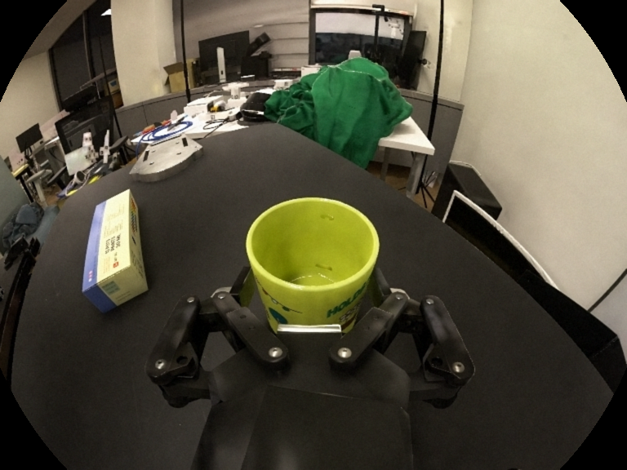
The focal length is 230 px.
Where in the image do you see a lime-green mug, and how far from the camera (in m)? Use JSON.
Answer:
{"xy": [308, 268], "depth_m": 0.232}

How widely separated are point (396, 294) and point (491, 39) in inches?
72.74

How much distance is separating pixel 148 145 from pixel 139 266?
52.2cm

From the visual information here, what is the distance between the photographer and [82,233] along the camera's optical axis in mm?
286

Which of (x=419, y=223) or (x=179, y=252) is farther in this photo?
(x=419, y=223)

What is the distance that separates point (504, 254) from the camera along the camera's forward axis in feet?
1.984

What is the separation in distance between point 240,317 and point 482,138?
1.709 metres

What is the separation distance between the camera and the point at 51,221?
0.792 meters

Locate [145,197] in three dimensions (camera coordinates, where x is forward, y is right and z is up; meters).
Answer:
(0.364, -0.320, 0.072)

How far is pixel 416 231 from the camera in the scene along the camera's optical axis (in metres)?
0.298

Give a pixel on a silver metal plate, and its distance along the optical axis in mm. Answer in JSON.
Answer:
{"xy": [166, 157], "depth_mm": 451}

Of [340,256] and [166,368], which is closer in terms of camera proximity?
[166,368]

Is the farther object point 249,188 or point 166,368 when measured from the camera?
point 249,188

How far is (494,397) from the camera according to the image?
131 millimetres

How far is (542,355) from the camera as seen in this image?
14.7 centimetres

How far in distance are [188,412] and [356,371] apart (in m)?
0.157

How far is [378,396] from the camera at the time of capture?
7.0cm

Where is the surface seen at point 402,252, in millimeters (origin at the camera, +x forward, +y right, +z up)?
(269, 108, -21)

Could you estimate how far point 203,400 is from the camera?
0.143m
